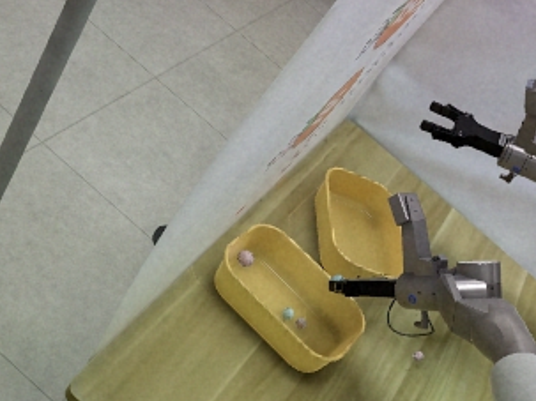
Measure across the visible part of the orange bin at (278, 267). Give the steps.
True span ≈ 25.0 cm
Edge pixels: (231, 242), (344, 355)
Span in pixels = sqrt((344 - 231)^2 + (355 - 242)^2) = 160 px
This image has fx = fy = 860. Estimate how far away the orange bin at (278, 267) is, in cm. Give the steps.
Distance = focal length * true span / span in pixels = 860 * 25.0 / 160 = 134.4 cm
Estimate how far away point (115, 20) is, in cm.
305.2
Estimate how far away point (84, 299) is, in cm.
217.7
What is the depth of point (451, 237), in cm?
181.8
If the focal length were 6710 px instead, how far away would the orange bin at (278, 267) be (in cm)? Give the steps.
Distance = focal length * true span / span in pixels = 6710 * 25.0 / 160 = 1048.4 cm
